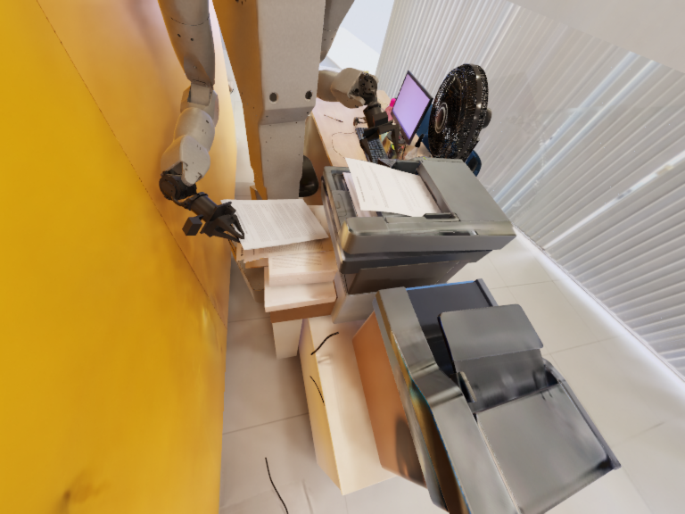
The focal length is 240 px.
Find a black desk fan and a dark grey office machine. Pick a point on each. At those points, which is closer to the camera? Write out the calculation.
Black desk fan: at (458, 96), depth ≈ 118.5 cm
Dark grey office machine: at (456, 189), depth ≈ 70.5 cm
Compare the depths: 70.5 < 118.5
Closer to the camera: dark grey office machine
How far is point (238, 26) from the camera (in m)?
0.662
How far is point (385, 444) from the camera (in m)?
0.694
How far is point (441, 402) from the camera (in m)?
0.459
